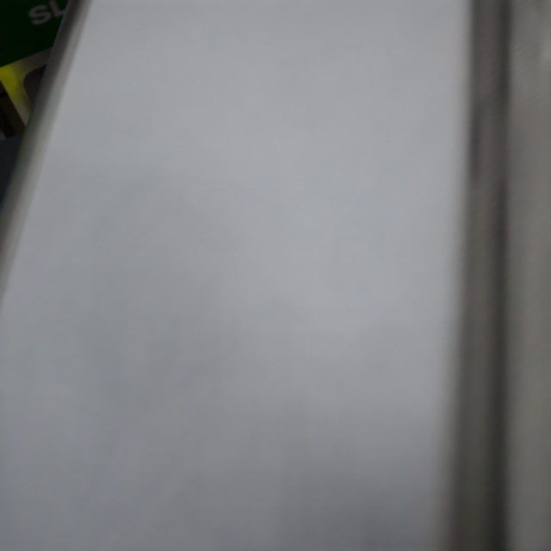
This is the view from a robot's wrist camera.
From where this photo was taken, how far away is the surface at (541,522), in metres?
The camera is 0.084 metres from the surface at (541,522).
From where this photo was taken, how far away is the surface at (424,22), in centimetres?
It's 11.9 centimetres away.
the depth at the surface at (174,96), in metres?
0.110 metres or so.
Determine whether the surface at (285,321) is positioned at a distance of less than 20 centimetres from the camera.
yep
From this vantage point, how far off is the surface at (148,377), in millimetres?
Depth: 91 millimetres.
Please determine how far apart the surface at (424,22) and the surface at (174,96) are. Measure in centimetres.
4.8 centimetres
